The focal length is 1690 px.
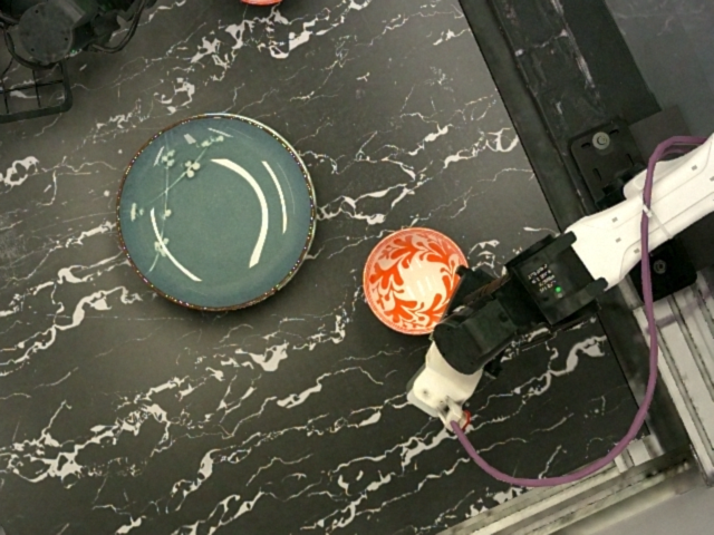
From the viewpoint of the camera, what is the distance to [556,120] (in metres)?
1.901

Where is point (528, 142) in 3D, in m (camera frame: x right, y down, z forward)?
(0.193, -0.141, 1.903)

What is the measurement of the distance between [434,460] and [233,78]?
480 mm

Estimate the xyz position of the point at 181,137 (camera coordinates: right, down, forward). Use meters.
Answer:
(-0.190, -0.141, 1.834)

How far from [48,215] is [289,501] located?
412 millimetres

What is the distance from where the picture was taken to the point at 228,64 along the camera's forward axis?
188.8 centimetres

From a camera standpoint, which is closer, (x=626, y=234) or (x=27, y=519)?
(x=626, y=234)

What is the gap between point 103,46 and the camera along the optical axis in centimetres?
167.7

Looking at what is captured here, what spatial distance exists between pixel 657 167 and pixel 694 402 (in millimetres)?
311

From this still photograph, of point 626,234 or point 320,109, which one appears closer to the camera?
point 626,234

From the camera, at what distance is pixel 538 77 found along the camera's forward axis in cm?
190.3

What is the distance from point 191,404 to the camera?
1.865 meters

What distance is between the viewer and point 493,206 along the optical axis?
1.891 metres

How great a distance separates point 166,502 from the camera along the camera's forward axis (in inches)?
73.16

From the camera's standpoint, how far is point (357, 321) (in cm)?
187.8

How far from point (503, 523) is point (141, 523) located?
15.78 inches

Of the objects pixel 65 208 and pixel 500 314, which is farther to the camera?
pixel 65 208
